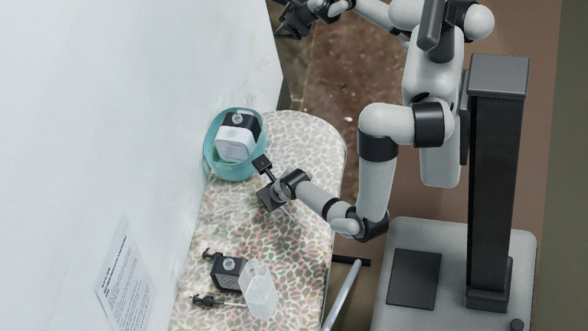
Q: Need depth of the notice at <122, 291> from the camera.
A: About 2.05 m
Q: the surface at <351, 182> or the black square dispenser at <250, 121> nearer to camera
A: The black square dispenser at <250, 121>
Q: The surface at <524, 315> is how far from the camera?
A: About 2.74 m
Q: What margin of depth does the surface at <546, 152> have over the surface at <238, 259>?
A: About 0.96 m
Q: How far into the scene is the surface at <457, 293>, counting from the camera?
A: About 2.81 m
Q: How much distance separates the camera from the surface at <220, 167>?
A: About 2.64 m
Q: is the surface at <498, 322> further away than 1.4 m from cam
A: Yes
Q: Can you estimate how far the surface at <498, 322> is from the notice at <122, 291>?
A: About 1.23 m
